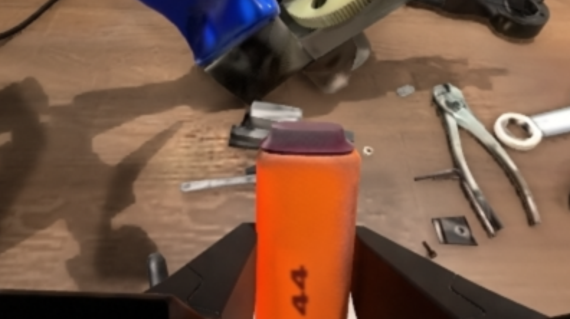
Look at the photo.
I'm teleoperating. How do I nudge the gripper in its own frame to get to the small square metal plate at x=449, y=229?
Right by 0.113 m; down by 0.067 m; forward by 0.148 m.
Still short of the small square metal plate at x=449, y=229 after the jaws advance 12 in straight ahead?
No.
